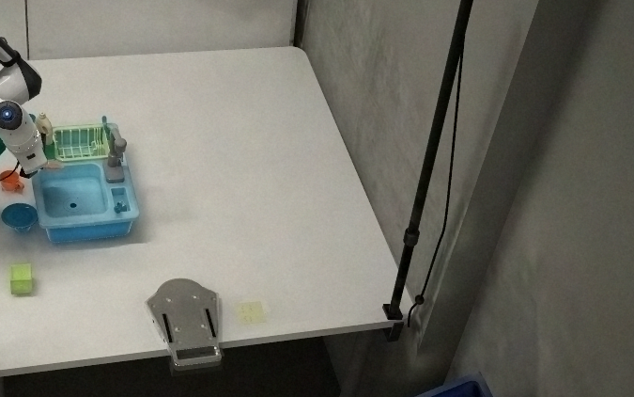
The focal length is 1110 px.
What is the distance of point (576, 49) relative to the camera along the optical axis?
2.33 m

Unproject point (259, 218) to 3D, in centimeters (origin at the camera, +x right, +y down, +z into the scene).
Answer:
(-16.2, 5.7, 313.5)

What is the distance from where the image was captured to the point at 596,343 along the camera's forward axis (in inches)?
92.82

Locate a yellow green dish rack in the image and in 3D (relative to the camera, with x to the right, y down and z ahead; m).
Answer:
[100, 126], at (-0.619, -0.206, 3.158)

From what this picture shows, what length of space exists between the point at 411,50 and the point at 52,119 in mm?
1137

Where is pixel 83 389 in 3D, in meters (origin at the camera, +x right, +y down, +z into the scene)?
(-0.749, 0.613, 3.508)

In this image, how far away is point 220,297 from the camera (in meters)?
2.90

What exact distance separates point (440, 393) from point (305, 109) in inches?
49.66

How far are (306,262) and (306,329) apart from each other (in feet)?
0.79

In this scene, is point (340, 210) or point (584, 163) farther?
point (340, 210)

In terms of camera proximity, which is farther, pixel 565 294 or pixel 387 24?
pixel 387 24

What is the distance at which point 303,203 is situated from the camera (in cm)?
320.6

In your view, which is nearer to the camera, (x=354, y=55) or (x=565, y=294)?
(x=565, y=294)

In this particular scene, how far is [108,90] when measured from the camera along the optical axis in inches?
135.52

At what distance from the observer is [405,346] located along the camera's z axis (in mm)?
3074

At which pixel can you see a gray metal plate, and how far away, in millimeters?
(193,325), 2794 millimeters

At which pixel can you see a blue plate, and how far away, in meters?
(17,213), 2.949 meters

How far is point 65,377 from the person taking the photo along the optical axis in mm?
3531

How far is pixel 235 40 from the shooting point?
144.59 inches

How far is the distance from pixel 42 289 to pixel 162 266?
321 mm
